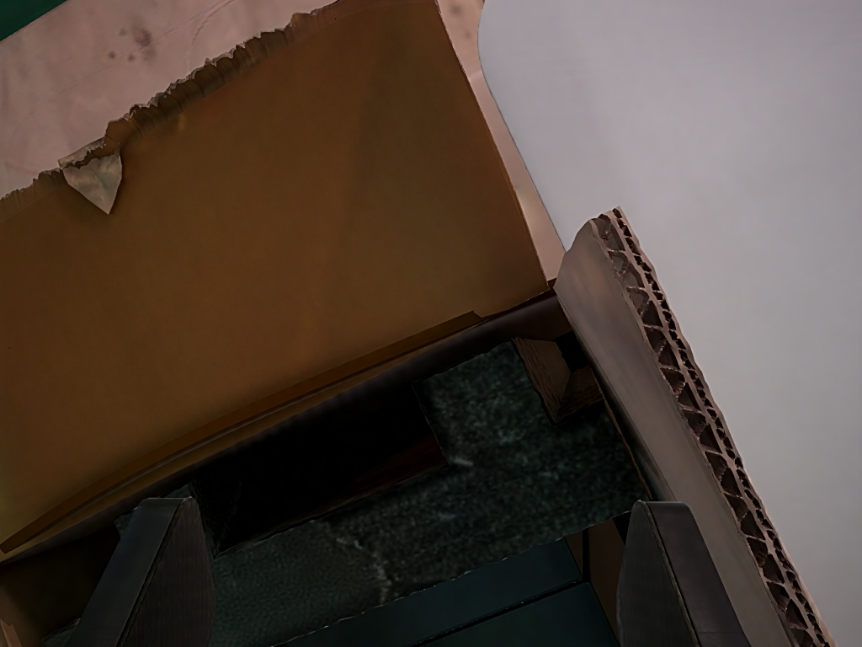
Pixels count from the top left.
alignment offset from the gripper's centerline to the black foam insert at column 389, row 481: left: 1.7 centimeters; down: 15.9 centimeters
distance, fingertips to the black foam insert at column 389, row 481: 25.2 centimeters
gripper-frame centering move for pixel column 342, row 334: left: 3.3 centimeters; down: 7.9 centimeters
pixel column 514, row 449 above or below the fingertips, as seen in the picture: above
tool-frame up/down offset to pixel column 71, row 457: down: 13.8 centimeters
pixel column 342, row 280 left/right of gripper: left
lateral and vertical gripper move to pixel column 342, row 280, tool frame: left: 3.3 centimeters; down: 6.0 centimeters
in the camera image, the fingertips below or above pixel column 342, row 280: below
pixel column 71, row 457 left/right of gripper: left
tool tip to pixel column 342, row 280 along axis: 19.9 centimeters
